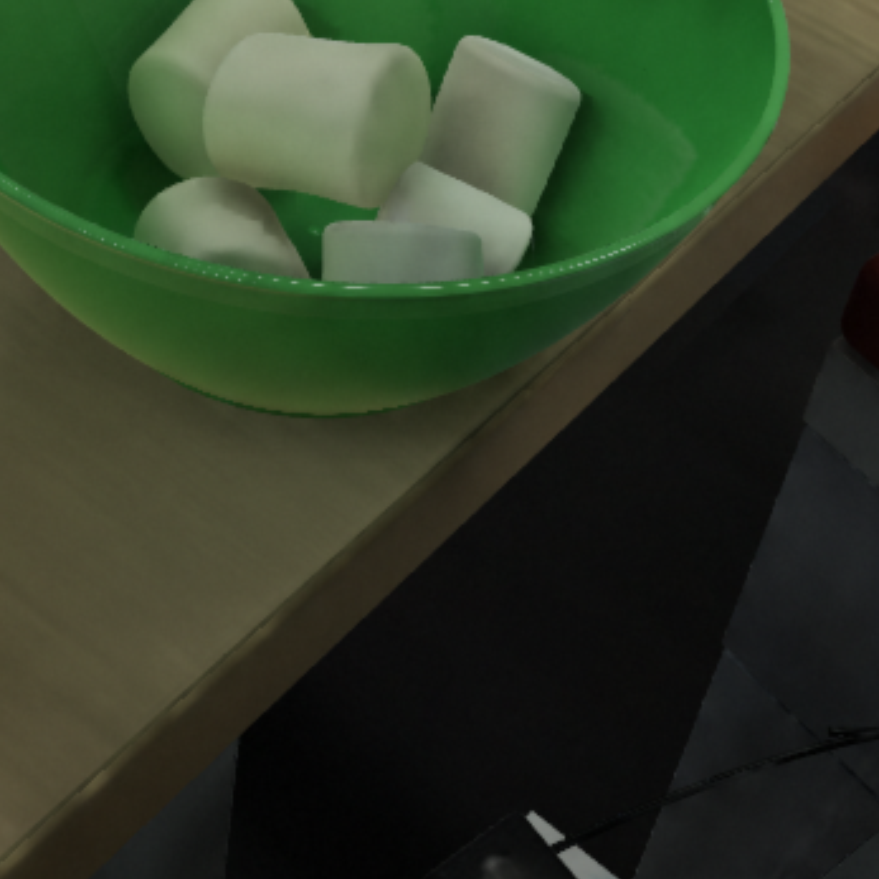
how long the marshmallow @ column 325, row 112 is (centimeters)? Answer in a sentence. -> The estimated length of the marshmallow @ column 325, row 112 is 4.2 cm.
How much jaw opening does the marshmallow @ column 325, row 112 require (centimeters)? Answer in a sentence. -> The estimated width of the marshmallow @ column 325, row 112 is 2.8 cm.
